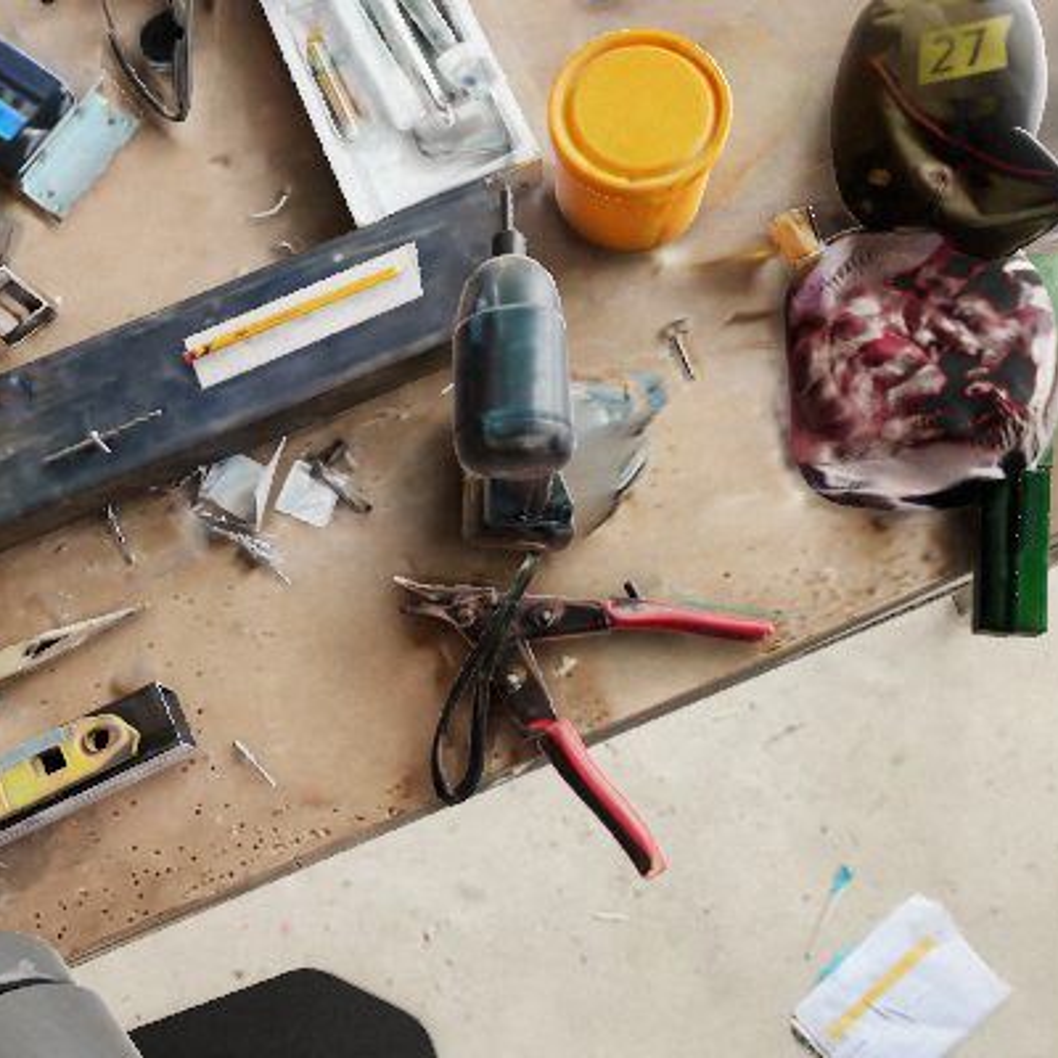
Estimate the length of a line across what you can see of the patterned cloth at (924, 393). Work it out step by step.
Real size ≈ 20.2 cm
Opposite edges: (924, 232), (924, 512)
Apparent size = 512 − 232 = 280 px
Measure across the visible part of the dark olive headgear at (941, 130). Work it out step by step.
Real size ≈ 14.1 cm
Opposite edges: (830, 130), (1036, 130)
Apparent size = 1036 − 830 = 206 px
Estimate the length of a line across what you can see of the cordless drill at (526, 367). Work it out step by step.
Real size ≈ 6.2 cm
Opposite edges: (452, 367), (568, 367)
Apparent size = 568 − 452 = 116 px
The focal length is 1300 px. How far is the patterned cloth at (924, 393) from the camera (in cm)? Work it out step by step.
Distance = focal length × real size / apparent size = 1300 × 20.2 / 280 = 93.8 cm
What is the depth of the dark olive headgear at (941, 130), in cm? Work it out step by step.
Distance = focal length × real size / apparent size = 1300 × 14.1 / 206 = 89.0 cm
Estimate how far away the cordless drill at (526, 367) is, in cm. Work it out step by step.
Distance = focal length × real size / apparent size = 1300 × 6.2 / 116 = 69.5 cm
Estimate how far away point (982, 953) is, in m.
1.644
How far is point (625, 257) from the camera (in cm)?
96.2
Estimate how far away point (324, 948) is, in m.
1.684
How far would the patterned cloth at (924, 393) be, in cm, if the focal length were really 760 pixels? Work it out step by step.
Distance = focal length × real size / apparent size = 760 × 20.2 / 280 = 54.8 cm
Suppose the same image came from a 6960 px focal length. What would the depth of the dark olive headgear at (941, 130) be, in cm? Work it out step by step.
Distance = focal length × real size / apparent size = 6960 × 14.1 / 206 = 476.4 cm
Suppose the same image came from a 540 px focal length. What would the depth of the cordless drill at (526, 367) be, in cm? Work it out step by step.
Distance = focal length × real size / apparent size = 540 × 6.2 / 116 = 28.9 cm
